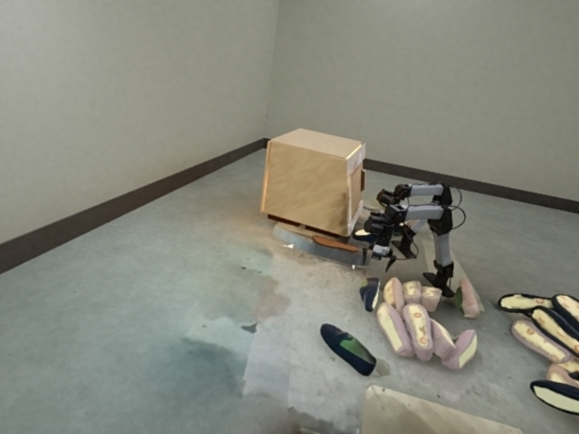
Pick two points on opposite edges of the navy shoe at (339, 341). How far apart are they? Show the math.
True size ≈ 23.3 cm
Edges: (321, 326), (373, 369)
Apparent size = √((373 - 321)² + (369 - 326)²) = 67 px
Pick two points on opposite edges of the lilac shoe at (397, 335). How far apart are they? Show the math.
True size ≈ 23.9 cm
Edges: (380, 304), (409, 356)
Apparent size = √((409 - 380)² + (356 - 304)²) = 60 px
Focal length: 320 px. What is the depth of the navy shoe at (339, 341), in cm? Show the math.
Distance = focal length · true size / apparent size = 320 · 23.3 / 67 = 111.3 cm
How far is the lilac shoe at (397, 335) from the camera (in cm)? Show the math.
Distance = focal length · true size / apparent size = 320 · 23.9 / 60 = 127.5 cm
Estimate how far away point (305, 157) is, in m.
1.65
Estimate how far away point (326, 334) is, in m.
1.16
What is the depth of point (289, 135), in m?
1.84
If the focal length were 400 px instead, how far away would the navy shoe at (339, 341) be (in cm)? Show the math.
Distance = focal length · true size / apparent size = 400 · 23.3 / 67 = 139.1 cm
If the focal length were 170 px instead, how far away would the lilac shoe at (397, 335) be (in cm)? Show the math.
Distance = focal length · true size / apparent size = 170 · 23.9 / 60 = 67.7 cm
